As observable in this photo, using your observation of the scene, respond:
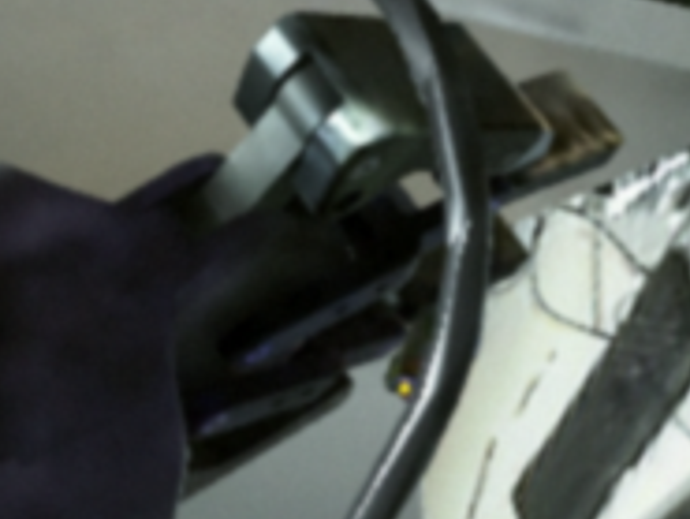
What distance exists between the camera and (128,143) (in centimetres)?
58.0

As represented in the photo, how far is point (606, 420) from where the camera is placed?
1721 millimetres

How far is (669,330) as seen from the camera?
1615 millimetres

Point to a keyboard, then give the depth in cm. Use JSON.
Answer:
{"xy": [632, 360], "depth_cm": 168.6}

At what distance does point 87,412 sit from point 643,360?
1.457 metres

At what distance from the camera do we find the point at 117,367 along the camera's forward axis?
25.1 centimetres

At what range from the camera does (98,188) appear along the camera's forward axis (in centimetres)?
66.7

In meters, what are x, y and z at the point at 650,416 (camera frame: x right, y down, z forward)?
(0.306, 0.157, 1.620)

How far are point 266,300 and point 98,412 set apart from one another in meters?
0.049

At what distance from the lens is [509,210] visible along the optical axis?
0.596 meters

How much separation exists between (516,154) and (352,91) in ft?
0.172

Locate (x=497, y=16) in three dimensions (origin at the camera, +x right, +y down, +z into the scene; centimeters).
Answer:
(3.8, -6.0, 39.9)

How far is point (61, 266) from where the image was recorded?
25.2 cm

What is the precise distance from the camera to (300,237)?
0.916 ft
